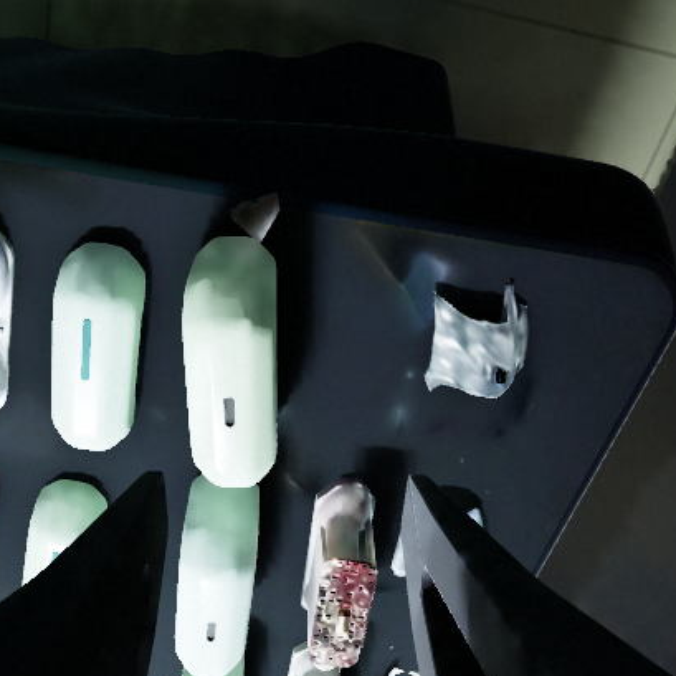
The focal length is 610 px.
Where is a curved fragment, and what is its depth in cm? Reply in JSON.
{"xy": [473, 357], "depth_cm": 15.2}
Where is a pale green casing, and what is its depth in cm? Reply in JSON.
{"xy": [86, 323], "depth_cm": 14.0}
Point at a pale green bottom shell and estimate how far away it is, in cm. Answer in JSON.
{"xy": [220, 399], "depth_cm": 13.1}
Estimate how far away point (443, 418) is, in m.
0.17
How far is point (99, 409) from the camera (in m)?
0.15
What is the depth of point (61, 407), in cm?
15.2
